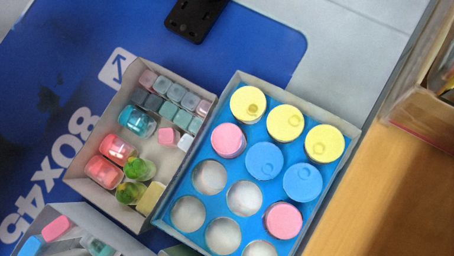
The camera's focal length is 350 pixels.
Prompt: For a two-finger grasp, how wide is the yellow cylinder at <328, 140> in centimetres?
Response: The physical width of the yellow cylinder at <328, 140> comes out to 4.9 cm.

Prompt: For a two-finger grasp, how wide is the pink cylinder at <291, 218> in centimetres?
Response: The physical width of the pink cylinder at <291, 218> comes out to 4.9 cm.

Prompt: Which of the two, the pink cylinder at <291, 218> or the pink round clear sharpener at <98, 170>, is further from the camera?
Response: Comparing how far the pink cylinder at <291, 218> and the pink round clear sharpener at <98, 170> are from the camera, the farther is the pink round clear sharpener.

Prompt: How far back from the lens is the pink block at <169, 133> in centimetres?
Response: In this image, the depth of the pink block at <169, 133> is roughly 47.8 cm.

